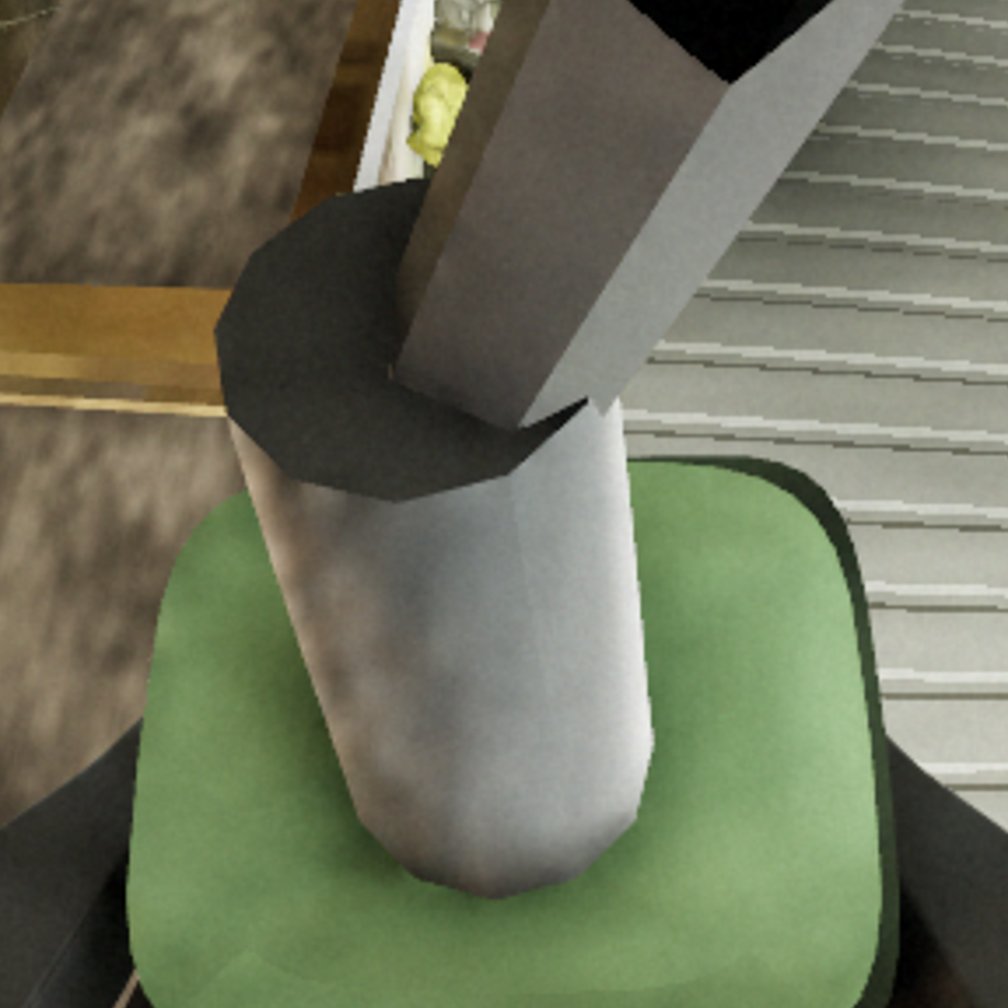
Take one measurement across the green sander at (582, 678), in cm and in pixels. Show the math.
Actual span ≈ 4.5 cm
Edge pixels: (158, 618), (884, 721)
Apparent span = √((884 − 158)² + (721 − 618)²) = 733 px
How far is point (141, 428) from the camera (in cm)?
139.8
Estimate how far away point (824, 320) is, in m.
1.683
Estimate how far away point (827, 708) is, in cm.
6.3
